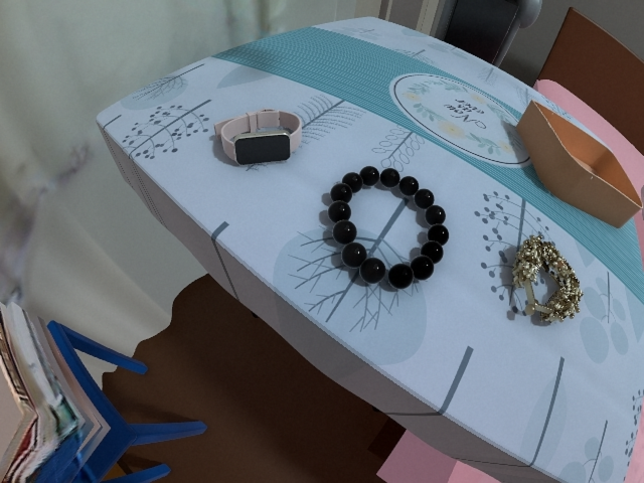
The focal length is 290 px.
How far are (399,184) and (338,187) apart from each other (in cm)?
5.0

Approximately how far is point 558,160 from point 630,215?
0.149 m

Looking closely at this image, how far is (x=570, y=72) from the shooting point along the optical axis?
100.3 cm

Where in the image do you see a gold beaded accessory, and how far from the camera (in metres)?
(538, 256), 0.171 metres

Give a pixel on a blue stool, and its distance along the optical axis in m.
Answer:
(116, 436), 0.293 m

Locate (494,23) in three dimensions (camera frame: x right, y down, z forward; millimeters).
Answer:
(437, -551, 482)

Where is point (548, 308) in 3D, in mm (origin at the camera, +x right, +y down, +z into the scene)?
(154, 45, 148)

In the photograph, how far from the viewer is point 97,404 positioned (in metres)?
0.315

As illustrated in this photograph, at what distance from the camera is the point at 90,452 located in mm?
258

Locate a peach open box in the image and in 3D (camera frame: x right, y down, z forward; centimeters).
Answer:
(598,187), at (29.9, -5.8, 20.3)

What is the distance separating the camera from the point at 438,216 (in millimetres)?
184

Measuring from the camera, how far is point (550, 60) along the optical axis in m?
1.041

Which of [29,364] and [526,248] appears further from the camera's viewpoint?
[29,364]

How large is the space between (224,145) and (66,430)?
1.341 feet

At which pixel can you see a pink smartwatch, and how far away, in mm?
(271, 142), 201 mm

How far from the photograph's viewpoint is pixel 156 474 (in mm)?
486

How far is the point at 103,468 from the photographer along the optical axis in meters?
0.256

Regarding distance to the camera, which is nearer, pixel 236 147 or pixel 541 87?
pixel 236 147

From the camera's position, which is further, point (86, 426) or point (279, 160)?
point (86, 426)

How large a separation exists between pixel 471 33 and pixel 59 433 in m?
1.124

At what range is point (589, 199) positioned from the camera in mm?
219

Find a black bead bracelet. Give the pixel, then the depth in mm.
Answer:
(438, 234), 175 mm
